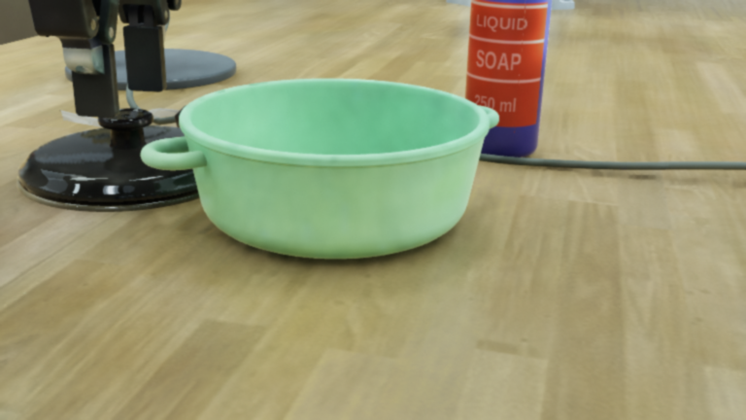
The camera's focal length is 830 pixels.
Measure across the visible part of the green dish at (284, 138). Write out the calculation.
Real size ≈ 14.7 cm
Edges: (156, 168), (476, 168)
Size in the image = 476 − 156 = 320 px
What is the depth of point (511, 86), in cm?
51.4
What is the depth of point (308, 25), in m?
1.017
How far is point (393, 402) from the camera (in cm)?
28.0
